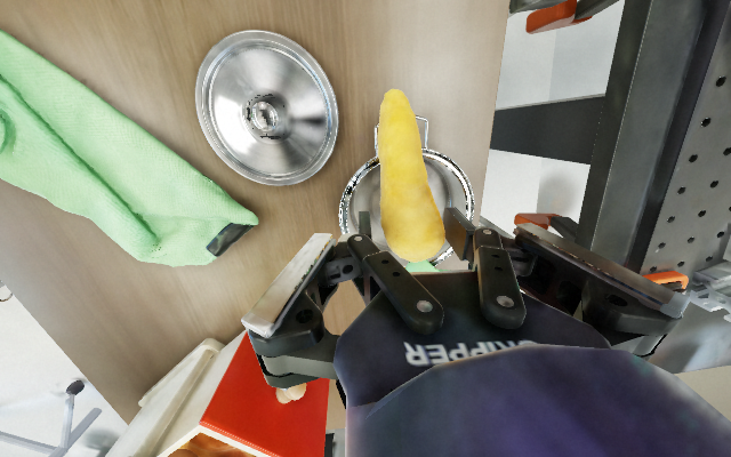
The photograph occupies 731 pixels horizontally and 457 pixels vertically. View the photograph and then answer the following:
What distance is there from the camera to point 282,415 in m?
0.20

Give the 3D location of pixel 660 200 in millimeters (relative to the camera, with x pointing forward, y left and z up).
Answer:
(192, -244, 23)

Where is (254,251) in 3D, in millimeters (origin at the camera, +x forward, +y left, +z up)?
(215, 103, -22)

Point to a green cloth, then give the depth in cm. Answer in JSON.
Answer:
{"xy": [46, 155], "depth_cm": 15.9}

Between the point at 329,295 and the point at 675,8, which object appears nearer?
the point at 329,295

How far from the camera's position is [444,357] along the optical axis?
0.212ft

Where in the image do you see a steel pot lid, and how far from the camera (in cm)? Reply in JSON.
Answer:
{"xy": [260, 104], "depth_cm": 15.4}

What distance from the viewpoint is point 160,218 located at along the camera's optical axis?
19.4 cm

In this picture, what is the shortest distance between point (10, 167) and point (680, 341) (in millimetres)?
651

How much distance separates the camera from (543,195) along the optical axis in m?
0.96

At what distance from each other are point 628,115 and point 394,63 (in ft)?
0.59

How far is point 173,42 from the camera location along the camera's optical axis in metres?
0.15

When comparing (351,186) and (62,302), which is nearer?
(351,186)

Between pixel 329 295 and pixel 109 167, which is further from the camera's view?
pixel 109 167

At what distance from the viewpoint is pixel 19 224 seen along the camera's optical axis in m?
0.20

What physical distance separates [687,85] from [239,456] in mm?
491

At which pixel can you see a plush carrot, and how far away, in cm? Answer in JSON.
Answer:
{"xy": [415, 241], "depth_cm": 14.8}

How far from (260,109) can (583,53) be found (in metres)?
1.11

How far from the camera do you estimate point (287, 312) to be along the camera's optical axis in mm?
79

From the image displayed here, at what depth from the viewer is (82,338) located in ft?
0.83
